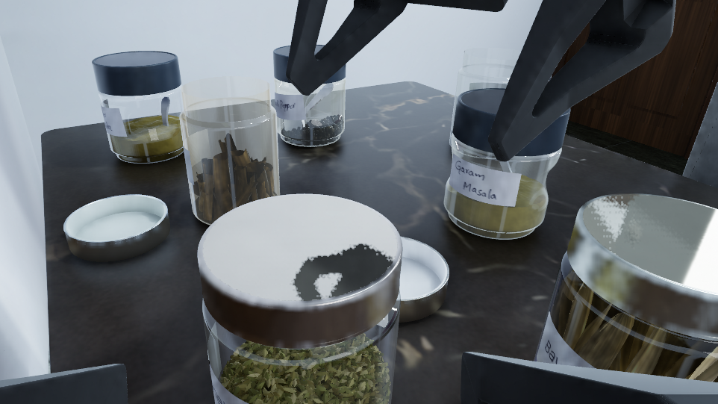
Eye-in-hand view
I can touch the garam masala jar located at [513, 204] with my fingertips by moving 151 millimeters to the right, 13 millimeters up and 251 millimeters forward.
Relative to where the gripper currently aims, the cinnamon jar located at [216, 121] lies 81 millimeters to the left and 78 millimeters up.
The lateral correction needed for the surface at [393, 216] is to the right.
